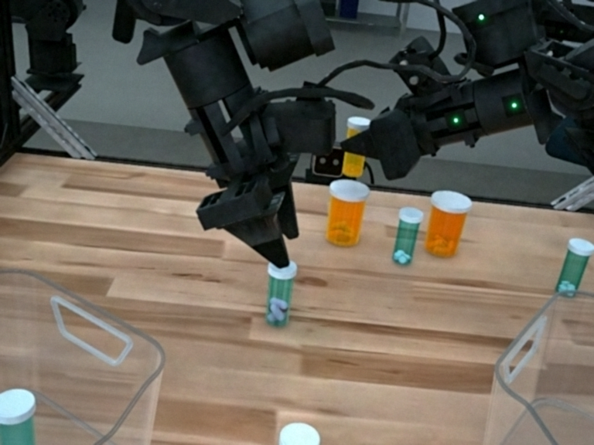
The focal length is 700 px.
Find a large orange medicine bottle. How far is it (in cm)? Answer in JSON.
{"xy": [451, 223], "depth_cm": 79.1}
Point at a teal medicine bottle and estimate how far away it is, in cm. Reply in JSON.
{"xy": [277, 289], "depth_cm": 63.8}
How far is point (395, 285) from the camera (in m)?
0.749
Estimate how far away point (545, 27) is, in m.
1.058
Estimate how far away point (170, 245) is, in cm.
77.3
